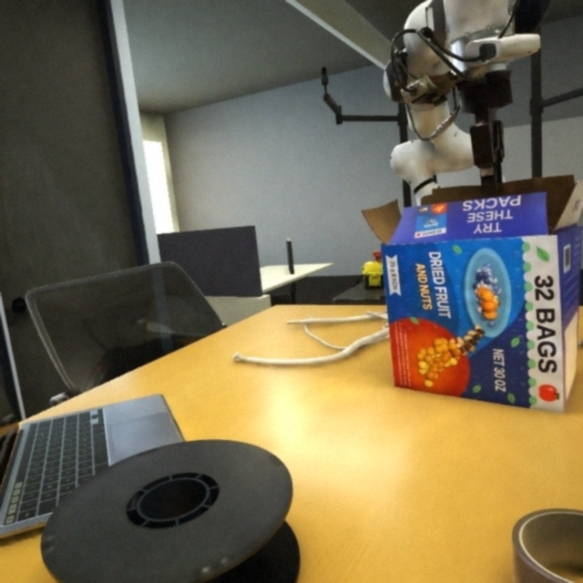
How far is the thick white rope located at [362, 341] from me, looking through this camera? roughly 967 mm
Can you tell how far pixel [355, 426] is from the camera? roughly 640 mm
What's the 3D distance pixel [355, 426] to the thick white rope located at [362, 341]? roughly 341 mm
Can you measure pixel [277, 321] to the cardboard box located at [472, 261]? roughly 719 mm
